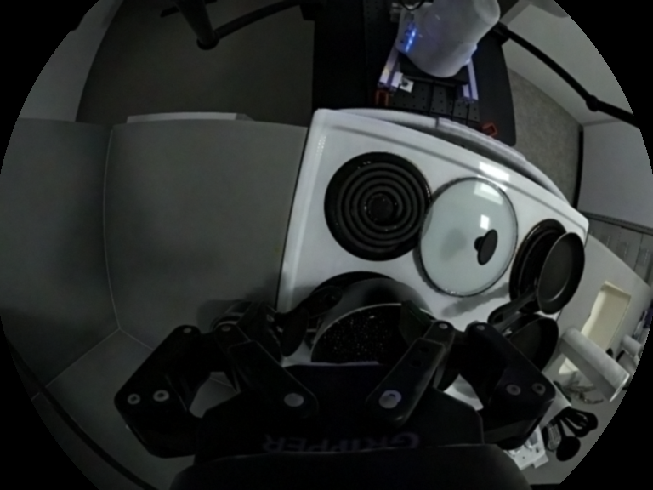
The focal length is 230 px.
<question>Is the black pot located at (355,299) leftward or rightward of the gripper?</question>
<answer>That's right.</answer>
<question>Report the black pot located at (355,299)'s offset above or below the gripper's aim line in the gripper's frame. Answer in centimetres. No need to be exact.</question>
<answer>Move the gripper 6 centimetres down.</answer>
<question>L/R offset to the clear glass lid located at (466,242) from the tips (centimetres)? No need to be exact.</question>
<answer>24 centimetres to the right, roughly.</answer>
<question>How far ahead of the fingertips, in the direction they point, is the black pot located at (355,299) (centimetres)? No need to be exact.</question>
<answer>17 centimetres.</answer>
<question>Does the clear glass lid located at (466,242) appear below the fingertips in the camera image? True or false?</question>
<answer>False.</answer>
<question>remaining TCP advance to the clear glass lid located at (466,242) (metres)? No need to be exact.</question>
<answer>Approximately 0.20 metres.</answer>
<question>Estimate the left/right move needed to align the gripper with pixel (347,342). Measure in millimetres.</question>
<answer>Around 35 millimetres to the right.</answer>
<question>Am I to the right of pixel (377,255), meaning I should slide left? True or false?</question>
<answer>False.</answer>
